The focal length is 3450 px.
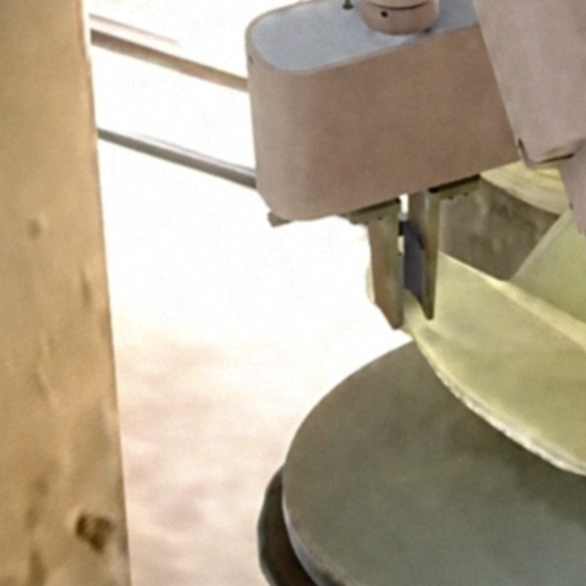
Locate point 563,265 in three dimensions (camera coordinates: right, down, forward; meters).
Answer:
(0.156, -0.016, 1.989)

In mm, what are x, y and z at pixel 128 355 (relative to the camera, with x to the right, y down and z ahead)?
(-173, 66, 3642)

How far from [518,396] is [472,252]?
1.651 ft

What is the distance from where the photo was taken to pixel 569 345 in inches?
70.60

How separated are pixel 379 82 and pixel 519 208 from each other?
550 millimetres

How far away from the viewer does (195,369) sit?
3609 mm

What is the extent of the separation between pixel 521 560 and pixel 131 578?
5.104 ft

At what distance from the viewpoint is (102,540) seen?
307.6 cm

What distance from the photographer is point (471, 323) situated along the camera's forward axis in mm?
1798

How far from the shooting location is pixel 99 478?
305.2 cm

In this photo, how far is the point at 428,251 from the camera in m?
1.734

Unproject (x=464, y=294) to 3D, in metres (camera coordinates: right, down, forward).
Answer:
(0.091, 0.001, 1.841)

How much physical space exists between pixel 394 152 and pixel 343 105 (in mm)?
47

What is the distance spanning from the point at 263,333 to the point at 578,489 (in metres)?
1.900

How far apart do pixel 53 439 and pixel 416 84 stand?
1.390 metres

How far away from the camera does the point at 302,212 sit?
1.669 meters

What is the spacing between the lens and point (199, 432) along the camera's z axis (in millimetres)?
3498

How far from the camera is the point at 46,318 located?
9.646 feet
